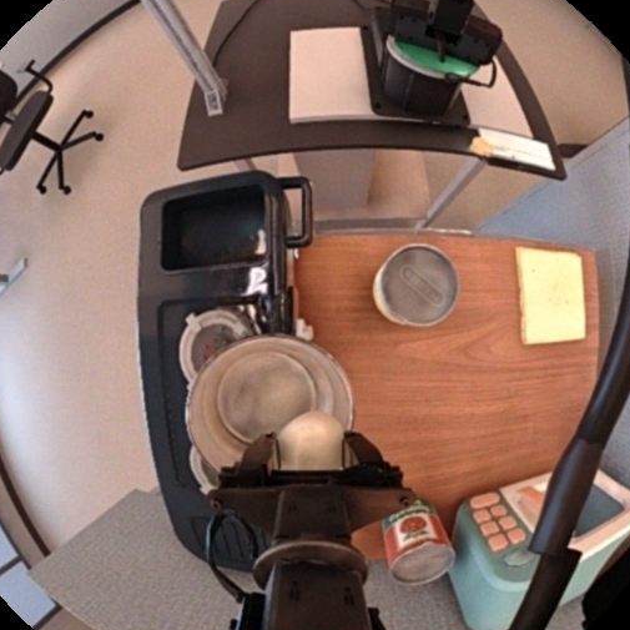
For this image, determine the depth of the red tomato sauce can located at [406, 538]. (in cm) Tell me briefly.
Answer:
About 20.2cm from the camera.
How far away from the viewer does the yellow cloth located at [557, 295] sit? (in cm) Tell me briefly.
Answer:
It's roughly 24.2cm from the lens.
Determine the distance from the red tomato sauce can located at [406, 538] to pixel [288, 601]. (in cm) Tell me briefly.
Answer:
Looks like 22.7cm.
How far away does pixel [398, 377] sit from the point where this was shot? (in cm) Tell me briefly.
Answer:
Roughly 26.7cm.
Measure how far the yellow cloth located at [557, 295] and pixel [104, 324] are from each other. (in cm) Tell me briefly.
Answer:
roughly 152.7cm
Find the distance between pixel [104, 324] and the camera. (in cm) Tell me briefly.
Answer:
Close to 108.5cm.
Between pixel [198, 493] and pixel [288, 601], what's closest to the camera? Tell me briefly.
Answer:
Pixel [288, 601], by the look of it.
